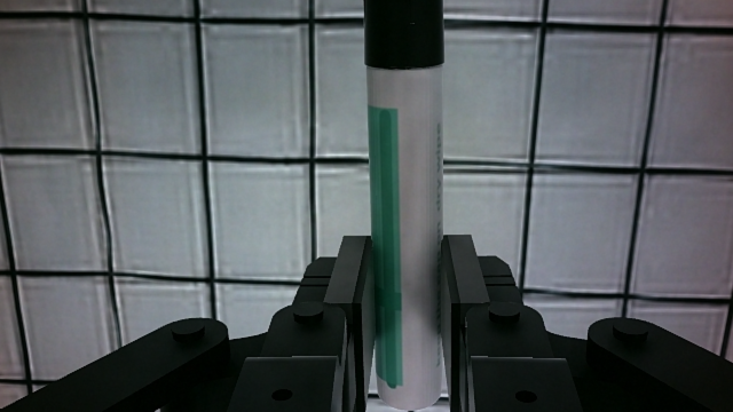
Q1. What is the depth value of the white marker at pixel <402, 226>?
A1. ~14.3 cm

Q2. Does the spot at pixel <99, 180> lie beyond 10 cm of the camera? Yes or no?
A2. yes

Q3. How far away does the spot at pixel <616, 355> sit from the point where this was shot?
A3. ~10.1 cm

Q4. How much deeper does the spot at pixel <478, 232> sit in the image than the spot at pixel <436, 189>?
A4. ~10.5 cm

